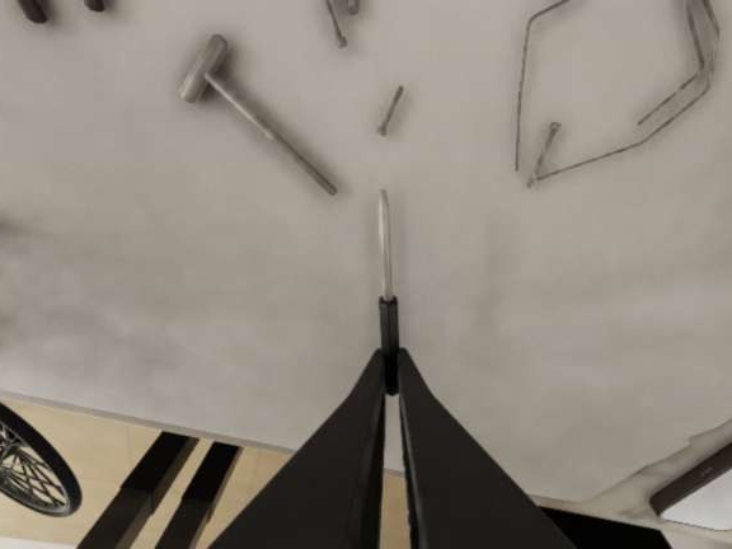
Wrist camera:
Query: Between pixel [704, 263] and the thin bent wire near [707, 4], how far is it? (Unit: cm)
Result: Approx. 9.1 cm
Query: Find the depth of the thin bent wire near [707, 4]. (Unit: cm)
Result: Approx. 6.6 cm
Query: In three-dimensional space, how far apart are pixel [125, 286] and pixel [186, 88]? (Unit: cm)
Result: Approx. 8.8 cm
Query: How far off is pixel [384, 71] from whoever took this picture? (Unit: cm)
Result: Approx. 8.6 cm
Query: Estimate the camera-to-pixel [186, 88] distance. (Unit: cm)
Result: Approx. 9.1 cm
